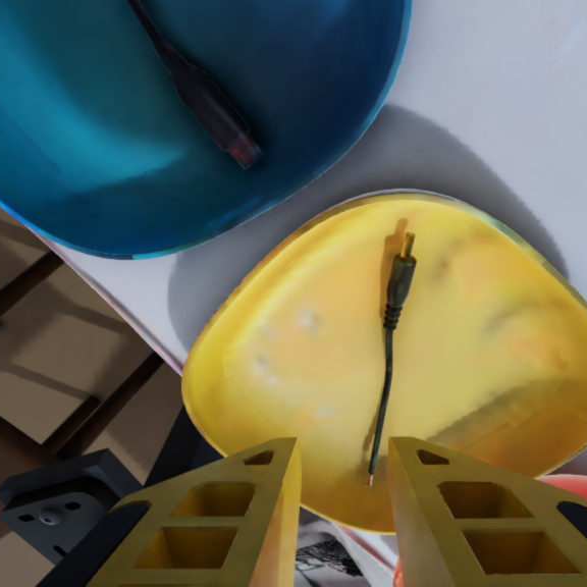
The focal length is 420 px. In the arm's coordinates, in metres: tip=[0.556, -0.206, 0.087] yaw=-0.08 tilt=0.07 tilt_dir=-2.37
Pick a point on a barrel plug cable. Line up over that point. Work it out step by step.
Barrel plug cable: pixel (398, 288)
Going straight down, the gripper lands at: (345, 285)
Gap right in the picture ~ 0.020 m
Gap up in the picture ~ 0.004 m
Picture right, in the arm's axes = (cos(yaw), sin(yaw)) = (cos(-0.08), sin(-0.08)) = (0.997, -0.080)
Picture up, in the arm's axes = (-sin(yaw), cos(yaw)) = (0.080, 0.997)
Move = gap right * picture right + gap up * picture up = 0.020 * (0.997, -0.080) + 0.004 * (0.080, 0.997) = (0.020, 0.002) m
Goal = tip + move = (0.556, -0.206) + (0.020, 0.002) = (0.576, -0.204) m
Distance to move = sqrt(0.020**2 + 0.002**2) = 0.02010 m
Lined up before moving (within 0.02 m)? 0.02010 >= 0.02, so no
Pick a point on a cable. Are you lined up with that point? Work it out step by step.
Cable: pixel (223, 113)
Going straight down, the gripper lands at: (345, 285)
Gap right in the picture ~ -0.036 m
Gap up in the picture ~ 0.065 m
Picture right, in the arm's axes = (cos(yaw), sin(yaw)) = (cos(-0.08), sin(-0.08)) = (0.997, -0.080)
Picture up, in the arm's axes = (-sin(yaw), cos(yaw)) = (0.080, 0.997)
Move = gap right * picture right + gap up * picture up = -0.036 * (0.997, -0.080) + 0.065 * (0.080, 0.997) = (-0.031, 0.068) m
Goal = tip + move = (0.556, -0.206) + (-0.031, 0.068) = (0.525, -0.138) m
Distance to move = sqrt((-0.031)**2 + 0.068**2) = 0.075 m
Lined up (within 0.02 m)? 0.075 >= 0.02, so no
